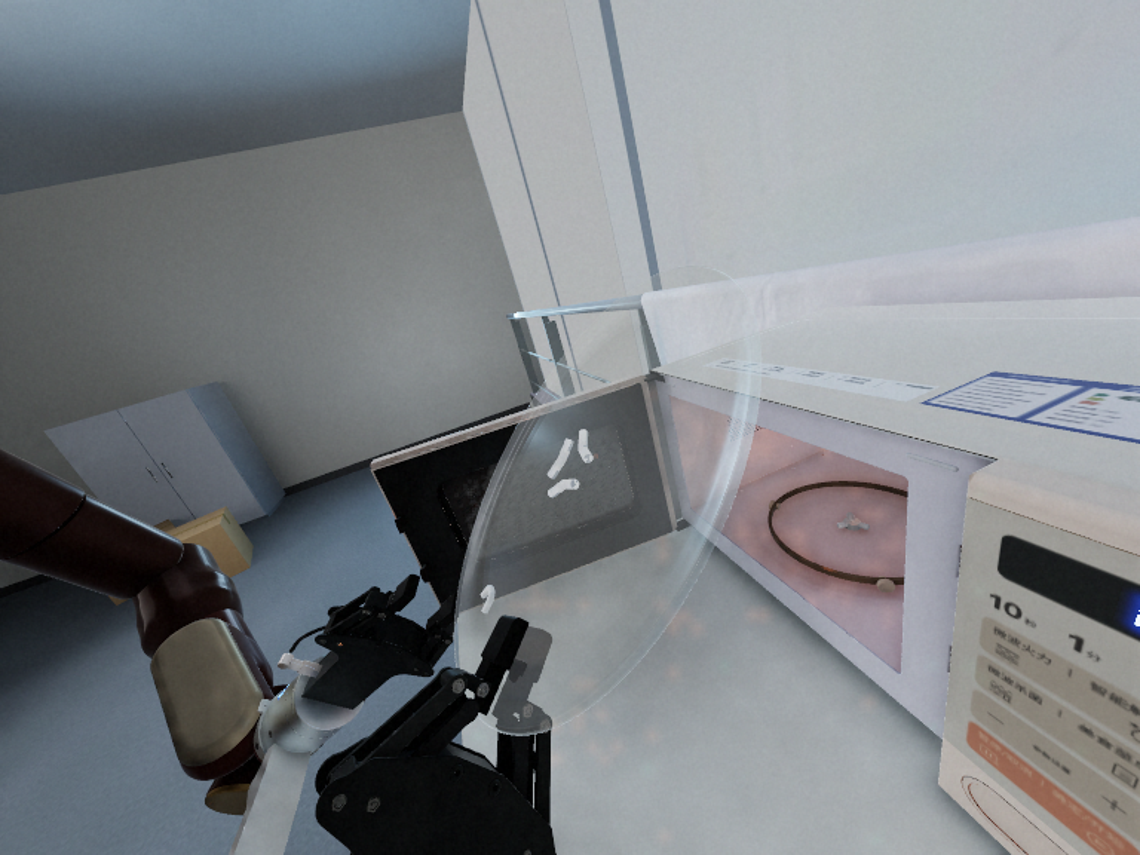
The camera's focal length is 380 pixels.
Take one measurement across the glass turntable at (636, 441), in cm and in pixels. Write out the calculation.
Physical size ≈ 20.7 cm
Edge pixels: (494, 728), (722, 271)
Apparent size = √((722 - 494)² + (728 - 271)²) = 511 px
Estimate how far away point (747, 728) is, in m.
0.33
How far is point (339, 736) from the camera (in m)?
1.25
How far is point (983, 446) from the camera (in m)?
0.20
